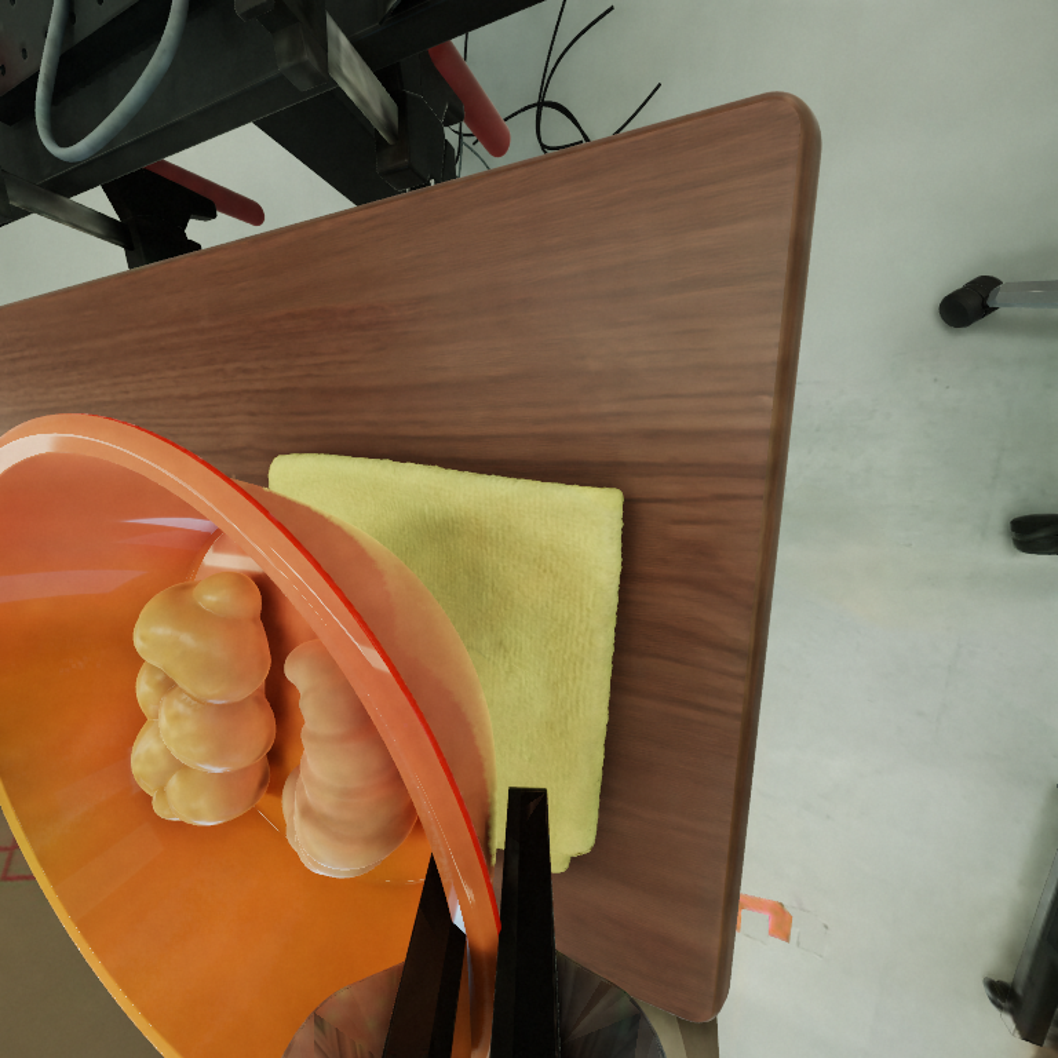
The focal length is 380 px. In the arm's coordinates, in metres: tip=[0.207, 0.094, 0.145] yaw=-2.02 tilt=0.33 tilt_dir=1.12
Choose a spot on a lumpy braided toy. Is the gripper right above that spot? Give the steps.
Lumpy braided toy: at (208, 656)
Spot straight below the gripper: (572, 659)
Offset right in the image ≈ -0.079 m
Offset up in the image ≈ 0.022 m
Image right, in the arm's axes = (cos(yaw), sin(yaw)) = (cos(-2.02), sin(-2.02)) = (-0.434, -0.901)
Image up, in the arm's axes = (-sin(yaw), cos(yaw)) = (0.901, -0.434)
Move = offset right × image right + offset up × image up = -0.079 × (-0.434, -0.901) + 0.022 × (0.901, -0.434) = (0.054, 0.062) m
Target = tip + move = (0.207, 0.094) + (0.054, 0.062) = (0.261, 0.156) m
Distance to move = √(0.054² + 0.062²) = 0.082 m
Lined up (within 0.02 m)? 0.082 ≥ 0.02, so no
